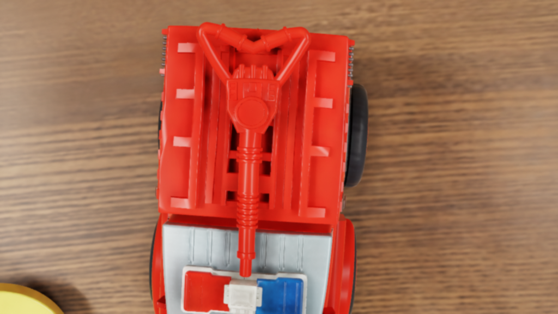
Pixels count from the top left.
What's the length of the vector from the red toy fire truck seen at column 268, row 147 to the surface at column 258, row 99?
0.015 meters
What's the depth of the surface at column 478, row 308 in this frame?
0.221 meters
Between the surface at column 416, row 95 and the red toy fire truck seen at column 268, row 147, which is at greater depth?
the surface at column 416, row 95
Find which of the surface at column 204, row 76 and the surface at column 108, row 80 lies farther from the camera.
the surface at column 108, row 80
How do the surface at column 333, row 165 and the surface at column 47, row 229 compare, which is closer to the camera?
the surface at column 333, row 165
